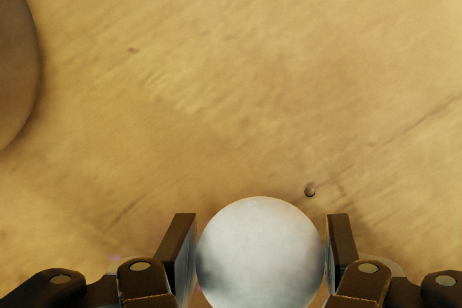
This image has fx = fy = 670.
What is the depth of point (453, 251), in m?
0.254
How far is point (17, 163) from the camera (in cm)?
24.7
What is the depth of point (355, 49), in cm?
23.4
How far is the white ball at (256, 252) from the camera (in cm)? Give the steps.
Actual size: about 3.8 cm
Edges: (196, 252), (323, 252)
Apparent size = 323 - 196 = 127 px
Distance from the camera = focal length * actual size / apparent size = 670 * 3.8 / 127 = 20.0 cm
